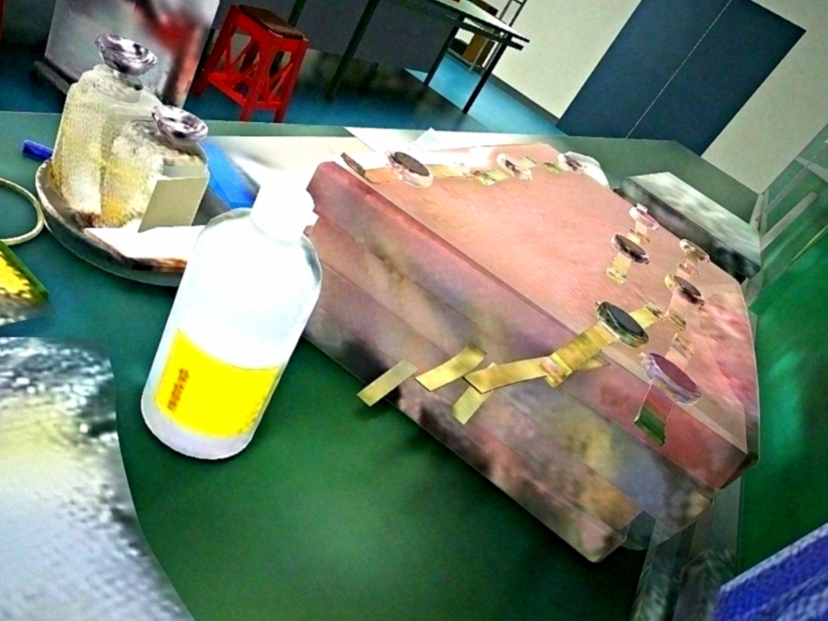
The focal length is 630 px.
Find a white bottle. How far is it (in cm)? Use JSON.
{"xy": [243, 315], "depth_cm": 30.5}
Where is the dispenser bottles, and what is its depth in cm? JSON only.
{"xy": [151, 159], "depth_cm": 42.2}
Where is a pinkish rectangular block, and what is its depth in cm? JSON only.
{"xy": [428, 417], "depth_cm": 47.1}
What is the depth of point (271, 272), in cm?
30.1
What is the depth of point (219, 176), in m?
0.614
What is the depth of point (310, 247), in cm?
32.9
